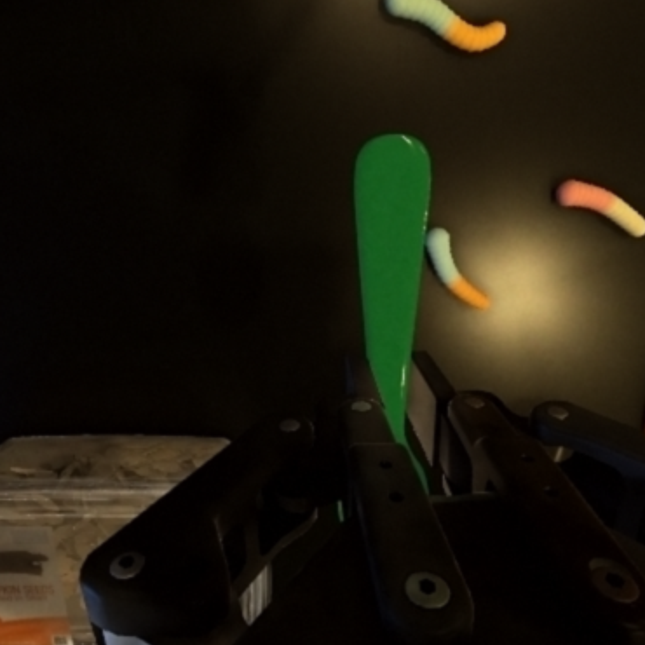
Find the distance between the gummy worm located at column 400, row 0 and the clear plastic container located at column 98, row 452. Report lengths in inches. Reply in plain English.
A string stretched from the gummy worm located at column 400, row 0 to the clear plastic container located at column 98, row 452 would measure 10.6 inches.

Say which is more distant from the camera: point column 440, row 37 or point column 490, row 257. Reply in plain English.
Of point column 440, row 37 and point column 490, row 257, the one sitting further away is point column 490, row 257.

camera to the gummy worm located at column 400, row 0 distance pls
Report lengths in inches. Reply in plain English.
Seen from the camera, the gummy worm located at column 400, row 0 lies at a depth of 8.0 inches.

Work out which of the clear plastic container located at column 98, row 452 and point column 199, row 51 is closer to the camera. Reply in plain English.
From the camera's viewpoint, the closer of the clear plastic container located at column 98, row 452 and point column 199, row 51 is point column 199, row 51.

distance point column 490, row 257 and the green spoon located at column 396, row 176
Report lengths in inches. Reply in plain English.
A straight line from point column 490, row 257 to the green spoon located at column 396, row 176 would be 5.5 inches long.

